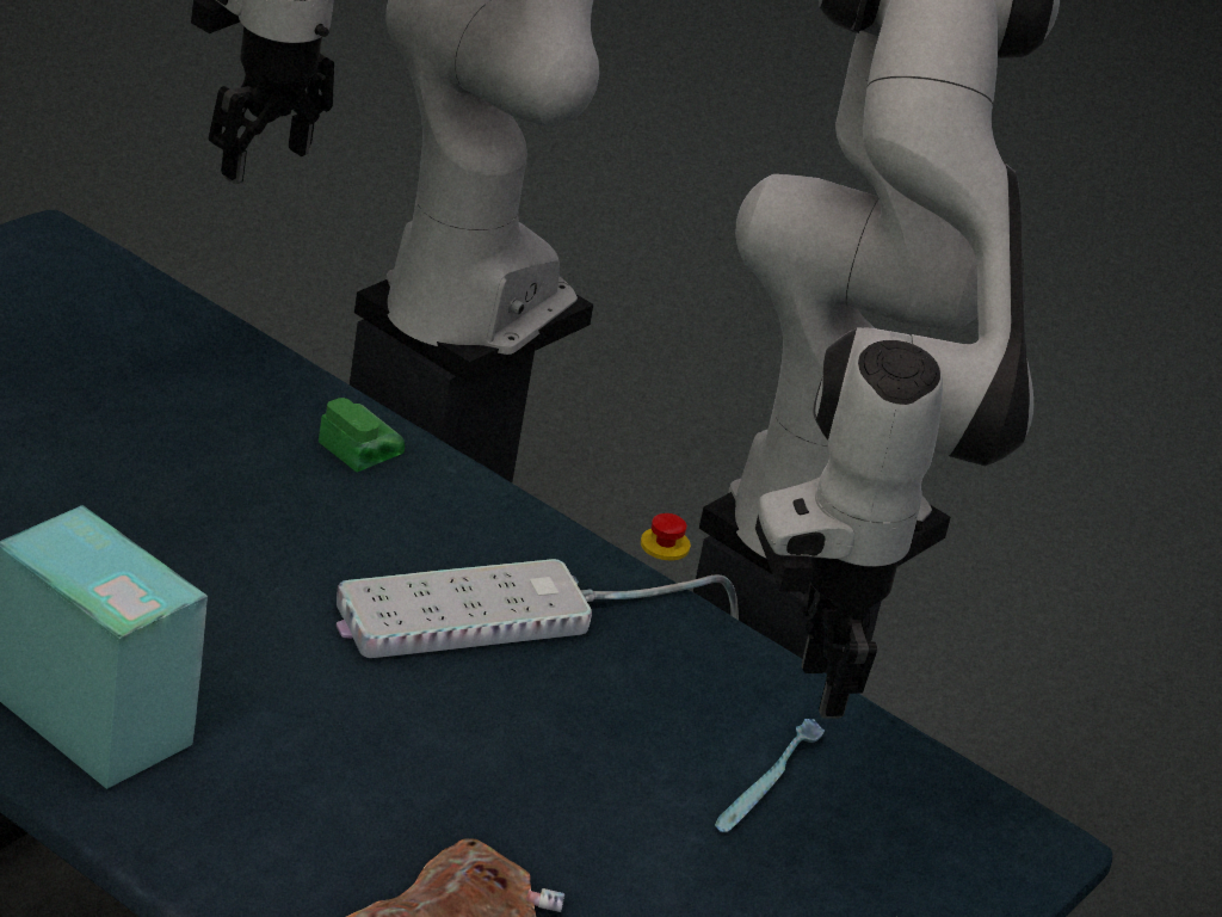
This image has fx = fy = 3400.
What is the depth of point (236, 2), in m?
3.215
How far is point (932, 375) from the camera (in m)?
2.798
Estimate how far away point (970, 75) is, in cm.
291.3
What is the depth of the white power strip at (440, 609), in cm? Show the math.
Actual span ≈ 25.7 cm
Edge pixels: (339, 621), (594, 593)
Span in the image = √((594 - 339)² + (621 - 593)²) = 257 px
Distance from the camera = focal length · actual span / span in the image = 3400 · 25.7 / 257 = 340.0 cm
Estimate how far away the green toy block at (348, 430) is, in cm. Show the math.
Actual span ≈ 8.0 cm
Edge pixels: (325, 411), (386, 460)
Span in the image = √((386 - 325)² + (460 - 411)²) = 78 px
Distance from the camera = focal length · actual span / span in the image = 3400 · 8.0 / 78 = 348.7 cm
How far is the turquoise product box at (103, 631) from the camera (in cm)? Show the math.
Actual span ≈ 23.9 cm
Edge pixels: (103, 519), (103, 786)
Span in the image = 786 - 519 = 267 px
Distance from the camera = focal length · actual span / span in the image = 3400 · 23.9 / 267 = 304.3 cm
